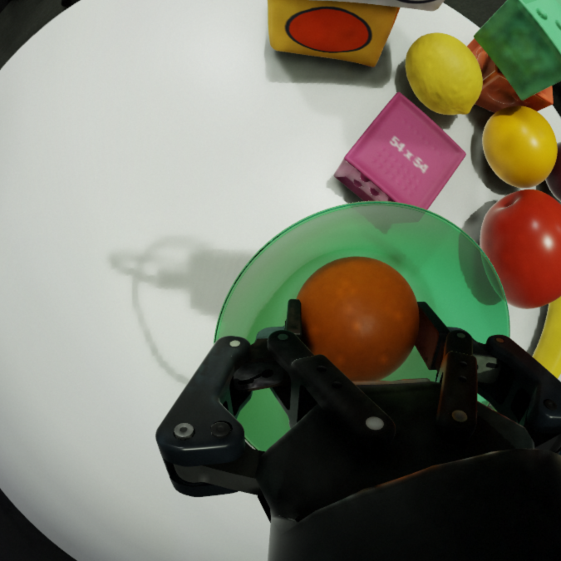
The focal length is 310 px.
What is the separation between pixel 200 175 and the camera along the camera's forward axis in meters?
0.21

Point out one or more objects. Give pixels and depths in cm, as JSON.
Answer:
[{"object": "yellow fruit", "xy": [529, 152], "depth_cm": 14.0}, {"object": "red apple", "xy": [520, 243], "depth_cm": 14.0}, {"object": "pink block", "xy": [407, 163], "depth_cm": 14.8}, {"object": "yellow lemon", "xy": [439, 66], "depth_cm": 13.9}, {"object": "green cube", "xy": [529, 57], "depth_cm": 10.2}]

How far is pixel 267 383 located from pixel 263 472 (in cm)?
5.5

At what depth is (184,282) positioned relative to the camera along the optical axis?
0.725 feet

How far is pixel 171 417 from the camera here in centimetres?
7.7

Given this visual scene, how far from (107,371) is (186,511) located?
0.18 m

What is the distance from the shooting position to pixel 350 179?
191 millimetres

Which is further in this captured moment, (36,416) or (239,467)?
(36,416)

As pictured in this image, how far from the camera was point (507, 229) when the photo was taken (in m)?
0.15

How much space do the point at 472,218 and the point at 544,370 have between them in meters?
0.15

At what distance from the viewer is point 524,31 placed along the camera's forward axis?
0.09 meters

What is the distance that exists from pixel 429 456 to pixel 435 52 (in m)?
0.21

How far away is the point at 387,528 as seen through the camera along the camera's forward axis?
3.2cm

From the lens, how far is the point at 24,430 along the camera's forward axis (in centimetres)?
27.1

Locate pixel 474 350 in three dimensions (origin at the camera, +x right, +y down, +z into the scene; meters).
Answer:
(0.085, 0.031, 0.114)

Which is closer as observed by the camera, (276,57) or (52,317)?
(276,57)

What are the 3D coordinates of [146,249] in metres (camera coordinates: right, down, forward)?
(-0.102, -0.023, 0.219)

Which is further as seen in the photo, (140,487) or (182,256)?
(140,487)
